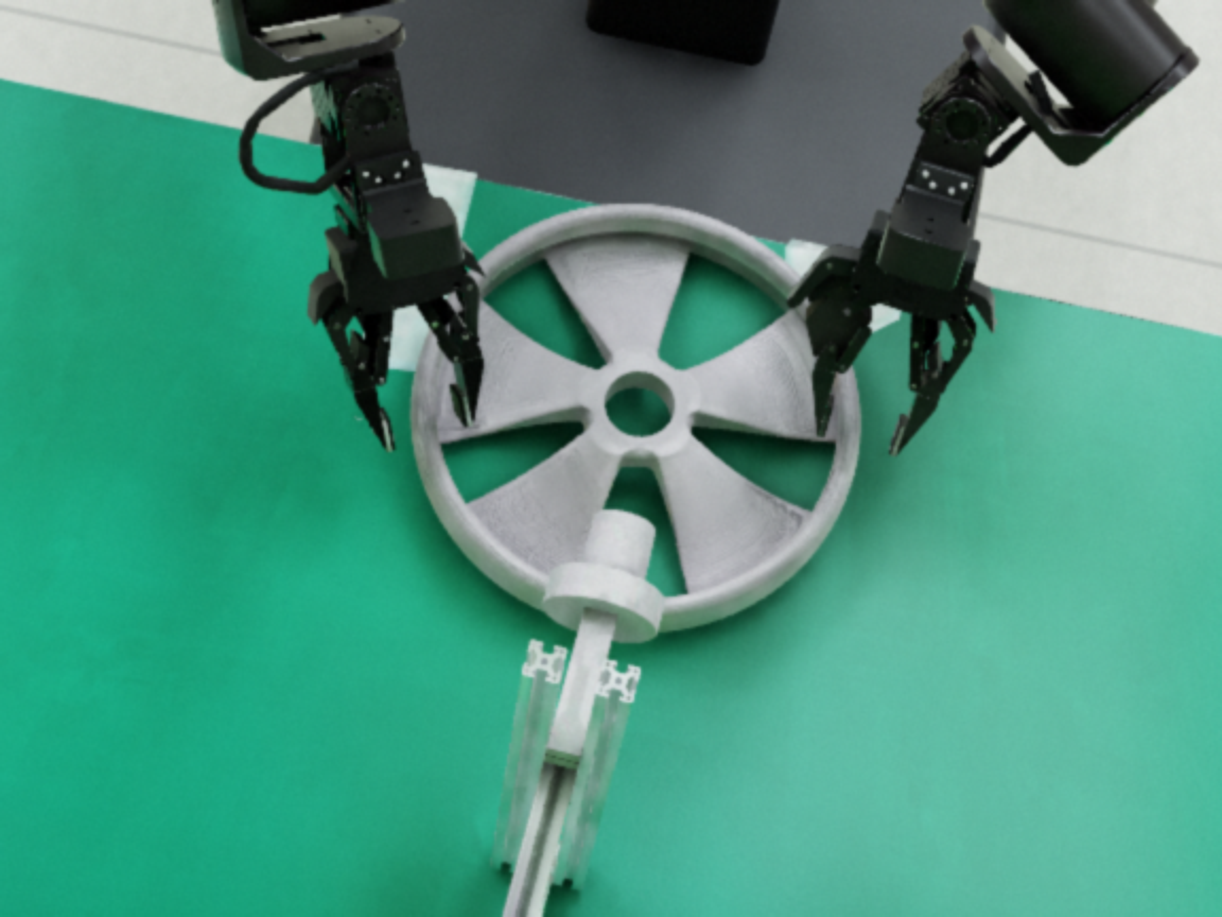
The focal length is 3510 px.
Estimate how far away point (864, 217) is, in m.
3.026
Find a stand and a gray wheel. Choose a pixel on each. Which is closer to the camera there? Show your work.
Stand: pixel (531, 828), depth ≈ 197.7 cm
Gray wheel: pixel (766, 538), depth ≈ 229.5 cm
Depths: 197.7 < 229.5
Answer: stand
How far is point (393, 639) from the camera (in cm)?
225.1
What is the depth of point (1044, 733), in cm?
228.8
